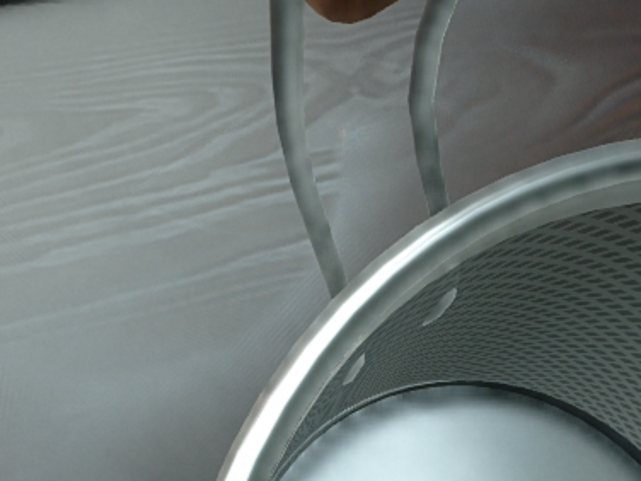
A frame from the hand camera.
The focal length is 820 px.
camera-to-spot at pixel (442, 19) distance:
9.7 centimetres
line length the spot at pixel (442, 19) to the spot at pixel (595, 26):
34.2 centimetres
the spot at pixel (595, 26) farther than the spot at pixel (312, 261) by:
5.7 centimetres
